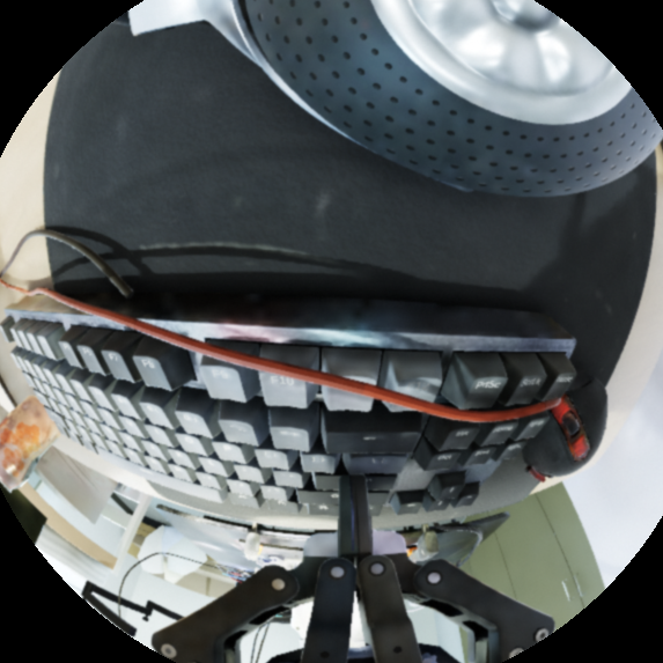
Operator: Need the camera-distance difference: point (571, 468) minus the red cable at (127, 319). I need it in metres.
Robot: 0.039 meters
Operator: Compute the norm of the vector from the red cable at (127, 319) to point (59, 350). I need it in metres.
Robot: 0.079 meters
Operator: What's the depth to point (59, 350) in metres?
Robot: 0.080 meters
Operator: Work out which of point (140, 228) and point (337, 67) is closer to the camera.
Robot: Point (337, 67)
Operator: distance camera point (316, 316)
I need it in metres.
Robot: 0.081 meters
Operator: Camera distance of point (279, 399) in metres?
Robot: 0.075 meters
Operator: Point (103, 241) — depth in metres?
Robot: 0.088 meters
